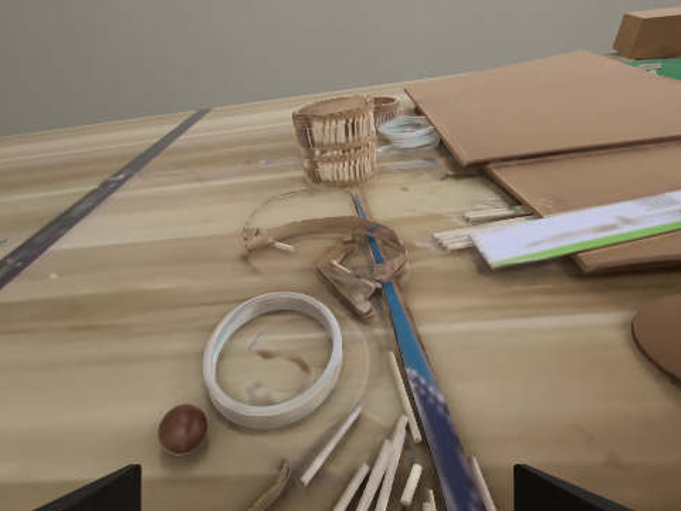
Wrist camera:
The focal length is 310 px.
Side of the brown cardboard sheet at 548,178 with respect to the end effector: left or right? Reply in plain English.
Pretty sure it's right.
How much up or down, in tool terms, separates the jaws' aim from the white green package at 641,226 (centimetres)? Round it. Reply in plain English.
Estimate: 7 cm up.
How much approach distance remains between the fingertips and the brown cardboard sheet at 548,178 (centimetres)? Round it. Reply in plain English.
It's 24 cm.
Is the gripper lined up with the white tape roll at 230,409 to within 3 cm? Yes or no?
No
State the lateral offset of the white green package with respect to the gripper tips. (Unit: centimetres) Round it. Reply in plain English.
25 cm right, roughly.
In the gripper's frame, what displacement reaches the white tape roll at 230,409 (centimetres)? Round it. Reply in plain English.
The gripper should go 5 cm left, 3 cm down and 9 cm forward.
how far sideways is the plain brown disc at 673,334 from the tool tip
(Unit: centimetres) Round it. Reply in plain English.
About 21 cm right, I think.
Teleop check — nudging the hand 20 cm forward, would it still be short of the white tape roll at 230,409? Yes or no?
No
